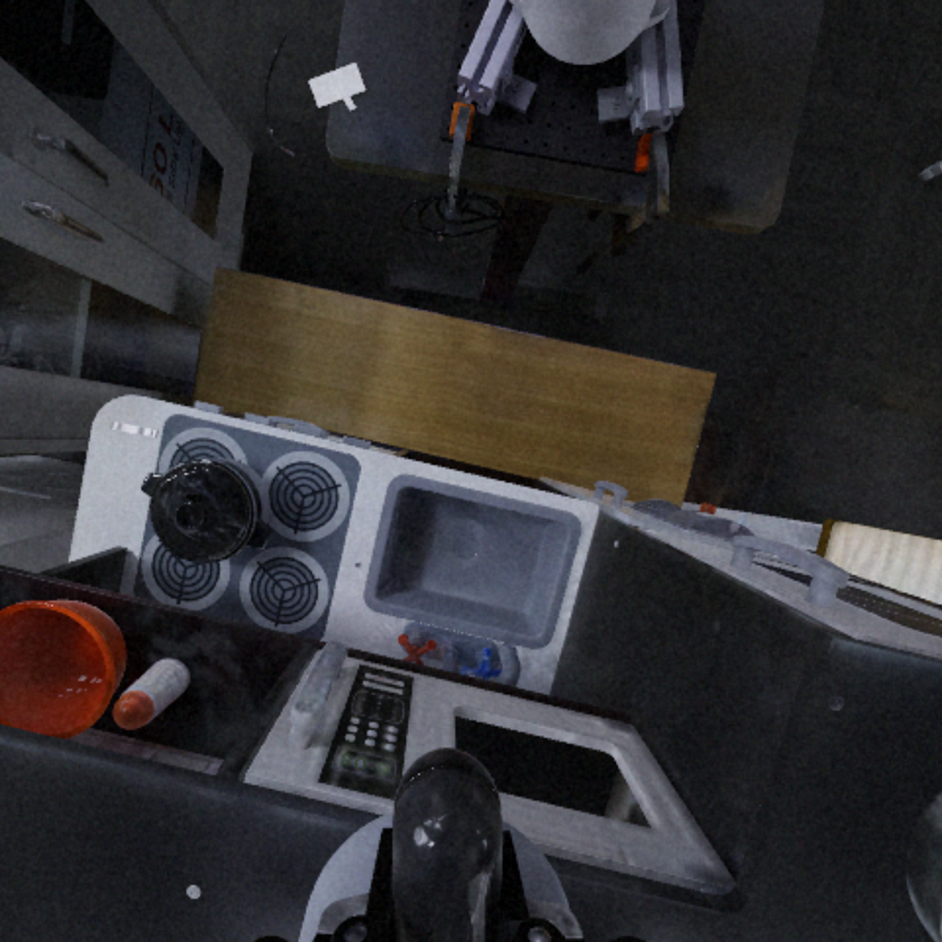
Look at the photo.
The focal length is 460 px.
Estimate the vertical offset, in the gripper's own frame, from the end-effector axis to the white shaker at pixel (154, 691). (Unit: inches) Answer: Down by 0.7 in
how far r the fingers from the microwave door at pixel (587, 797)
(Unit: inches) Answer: Approx. 8.3 in
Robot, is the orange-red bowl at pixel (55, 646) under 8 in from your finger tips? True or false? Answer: False
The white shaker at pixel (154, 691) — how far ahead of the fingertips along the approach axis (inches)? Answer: Approx. 8.6 in
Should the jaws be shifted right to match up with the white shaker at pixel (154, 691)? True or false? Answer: False
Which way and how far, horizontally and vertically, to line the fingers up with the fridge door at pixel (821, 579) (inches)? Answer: Right by 9.3 in and up by 3.0 in
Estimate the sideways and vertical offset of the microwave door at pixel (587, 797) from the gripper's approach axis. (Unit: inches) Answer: Right by 3.9 in and down by 2.7 in
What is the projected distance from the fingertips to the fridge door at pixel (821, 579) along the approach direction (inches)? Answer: Approx. 5.2 in
